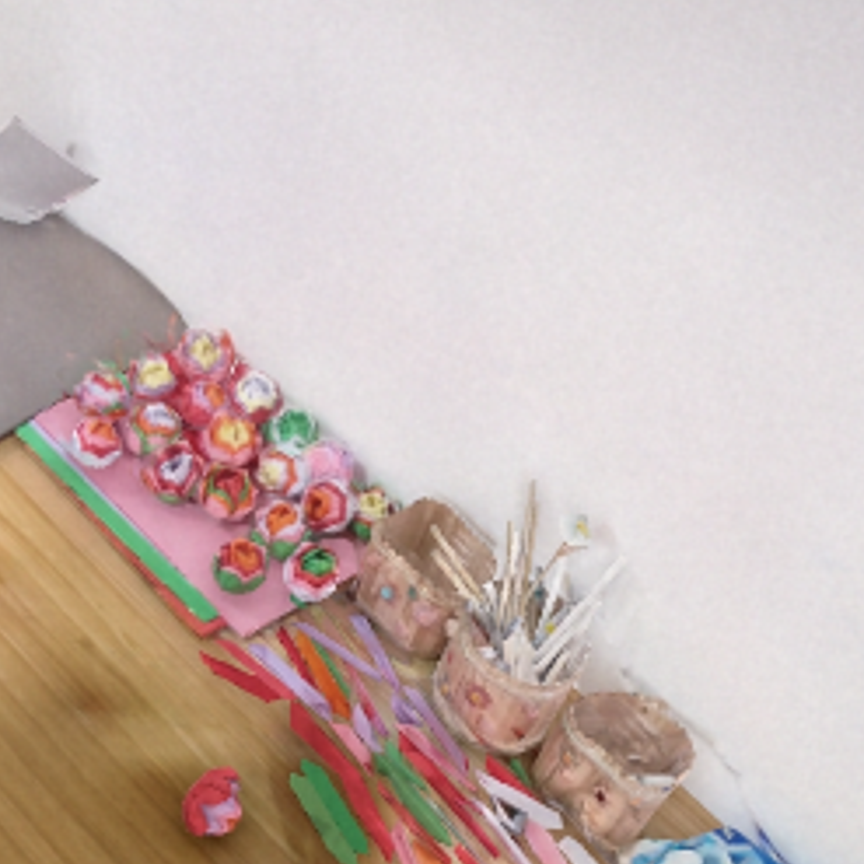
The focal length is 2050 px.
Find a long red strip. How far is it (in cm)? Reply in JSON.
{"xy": [302, 729], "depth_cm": 176.1}
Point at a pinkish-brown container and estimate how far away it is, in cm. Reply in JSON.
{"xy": [603, 736], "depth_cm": 178.5}
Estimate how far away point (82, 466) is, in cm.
189.8
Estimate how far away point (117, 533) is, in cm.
185.7
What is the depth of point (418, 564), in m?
1.91
